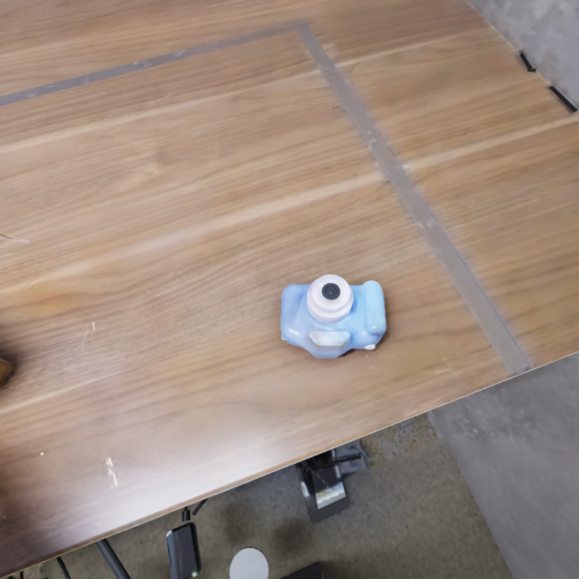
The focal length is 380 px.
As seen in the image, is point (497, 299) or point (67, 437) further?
point (497, 299)

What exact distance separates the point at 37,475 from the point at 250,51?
1.615ft

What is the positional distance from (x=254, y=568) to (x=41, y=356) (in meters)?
0.617

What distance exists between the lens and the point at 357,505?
101.9 cm

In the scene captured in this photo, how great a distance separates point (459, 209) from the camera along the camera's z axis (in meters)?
0.367

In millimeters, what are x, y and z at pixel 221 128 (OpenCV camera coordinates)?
(-75, -177, 420)

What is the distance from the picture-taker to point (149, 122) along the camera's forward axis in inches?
16.77

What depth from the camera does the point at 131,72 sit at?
1.518ft

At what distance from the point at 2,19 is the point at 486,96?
63.1 cm

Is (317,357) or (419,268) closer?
(317,357)

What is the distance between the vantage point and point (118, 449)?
11.10 inches

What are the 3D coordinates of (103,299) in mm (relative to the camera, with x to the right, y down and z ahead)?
(-162, 9, 334)

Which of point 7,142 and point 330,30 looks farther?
point 330,30

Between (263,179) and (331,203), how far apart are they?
0.074 meters

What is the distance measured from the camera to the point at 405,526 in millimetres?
997

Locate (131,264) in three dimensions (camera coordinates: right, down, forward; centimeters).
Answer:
(-14.4, -2.2, 34.9)

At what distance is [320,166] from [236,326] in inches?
7.50

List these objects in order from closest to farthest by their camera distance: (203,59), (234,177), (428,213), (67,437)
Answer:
(67,437), (428,213), (234,177), (203,59)

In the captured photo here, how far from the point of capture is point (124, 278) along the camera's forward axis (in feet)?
1.124

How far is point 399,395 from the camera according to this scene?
295mm

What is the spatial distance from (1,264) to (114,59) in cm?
29.4

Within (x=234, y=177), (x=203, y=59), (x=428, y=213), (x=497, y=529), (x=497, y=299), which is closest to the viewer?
(x=497, y=299)

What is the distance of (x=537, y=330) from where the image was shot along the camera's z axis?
315mm
